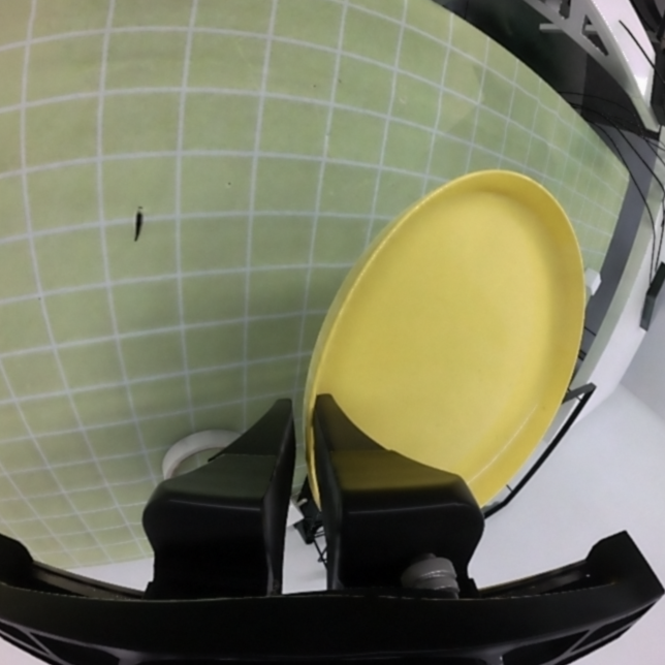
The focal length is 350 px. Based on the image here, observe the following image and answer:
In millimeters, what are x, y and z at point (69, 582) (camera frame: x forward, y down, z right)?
(44, 50, -52)

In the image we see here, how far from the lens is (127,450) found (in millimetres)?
257

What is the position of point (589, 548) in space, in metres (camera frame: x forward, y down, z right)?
(0.483, 0.417, 0.524)

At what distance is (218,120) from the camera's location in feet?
0.577

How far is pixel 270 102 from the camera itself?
0.604 feet

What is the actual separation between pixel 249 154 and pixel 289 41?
80mm

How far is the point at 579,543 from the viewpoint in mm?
496

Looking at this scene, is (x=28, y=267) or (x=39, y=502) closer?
(x=28, y=267)

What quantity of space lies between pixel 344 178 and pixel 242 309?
0.119 meters

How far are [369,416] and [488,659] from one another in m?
0.112

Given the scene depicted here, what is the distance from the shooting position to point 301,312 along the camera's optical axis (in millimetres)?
276

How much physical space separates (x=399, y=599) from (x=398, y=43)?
292 millimetres

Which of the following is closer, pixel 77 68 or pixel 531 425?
pixel 77 68

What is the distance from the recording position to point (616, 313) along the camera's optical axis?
581 millimetres

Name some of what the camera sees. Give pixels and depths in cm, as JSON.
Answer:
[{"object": "white tape roll", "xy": [188, 447], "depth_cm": 27.1}]

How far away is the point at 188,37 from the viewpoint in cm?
14.0

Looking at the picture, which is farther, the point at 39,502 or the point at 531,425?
the point at 39,502

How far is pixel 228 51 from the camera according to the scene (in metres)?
0.155
